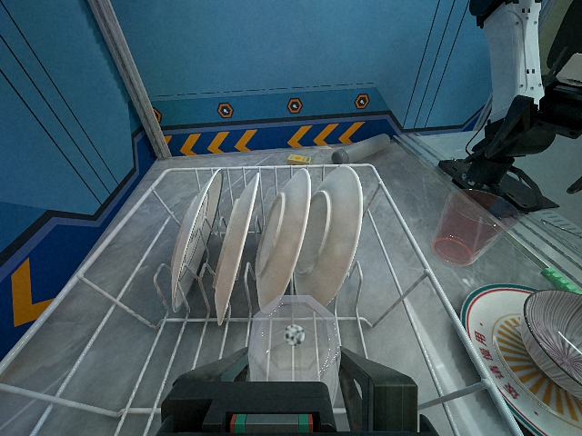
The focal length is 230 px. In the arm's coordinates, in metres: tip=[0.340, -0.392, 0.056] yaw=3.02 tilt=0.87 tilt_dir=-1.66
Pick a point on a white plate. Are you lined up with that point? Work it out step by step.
White plate: at (231, 253)
Where the gripper would land if lowered straight down: (295, 388)
Error right in the image ≈ -0.055 m
Error up in the image ≈ 0.071 m
Image right, in the arm's axes = (cos(yaw), sin(yaw)) = (cos(3.02), sin(3.02)) = (-0.993, 0.121)
Image up, in the arm's axes = (-sin(yaw), cos(yaw)) = (-0.121, -0.993)
Move = error right × image right + error up × image up = -0.055 × (-0.993, 0.121) + 0.071 × (-0.121, -0.993) = (0.046, -0.077) m
Target = tip + move = (0.340, -0.392) + (0.046, -0.077) = (0.386, -0.469) m
Length of the move = √(0.046² + (-0.077)²) = 0.090 m
Lined up (within 0.02 m)? 0.090 ≥ 0.02, so no
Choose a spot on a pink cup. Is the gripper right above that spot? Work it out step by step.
Pink cup: at (487, 213)
Where the gripper would land if lowered straight down: (295, 388)
Error right in the image ≈ 0.284 m
Error up in the image ≈ 0.196 m
Image right, in the arm's axes = (cos(yaw), sin(yaw)) = (cos(3.02), sin(3.02)) = (-0.993, 0.121)
Image up, in the arm's axes = (-sin(yaw), cos(yaw)) = (-0.121, -0.993)
Move = error right × image right + error up × image up = 0.284 × (-0.993, 0.121) + 0.196 × (-0.121, -0.993) = (-0.306, -0.160) m
Target = tip + move = (0.340, -0.392) + (-0.306, -0.160) = (0.034, -0.552) m
Length of the move = √((-0.306)² + (-0.160)²) = 0.345 m
Lined up (within 0.02 m)? 0.345 ≥ 0.02, so no
